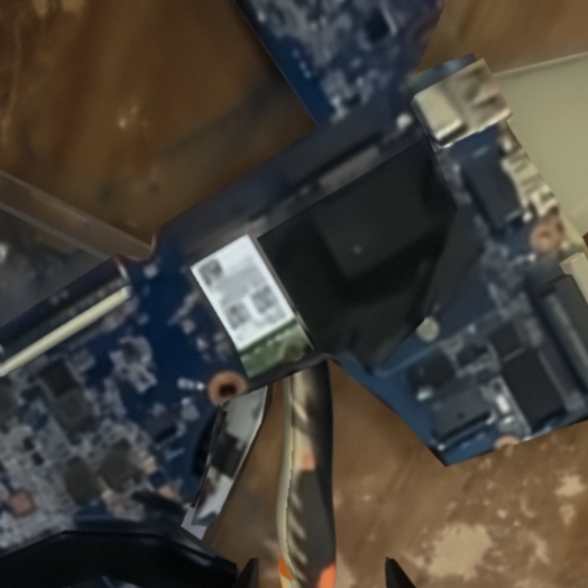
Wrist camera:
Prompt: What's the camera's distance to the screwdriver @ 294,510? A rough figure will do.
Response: 9 cm

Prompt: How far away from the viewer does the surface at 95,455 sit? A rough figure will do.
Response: 9 cm

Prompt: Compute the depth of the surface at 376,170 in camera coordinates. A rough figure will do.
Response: 8 cm

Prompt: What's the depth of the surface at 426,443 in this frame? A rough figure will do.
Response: 8 cm

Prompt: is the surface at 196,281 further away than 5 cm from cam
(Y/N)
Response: Y

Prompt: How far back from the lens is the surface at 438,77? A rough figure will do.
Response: 8 cm

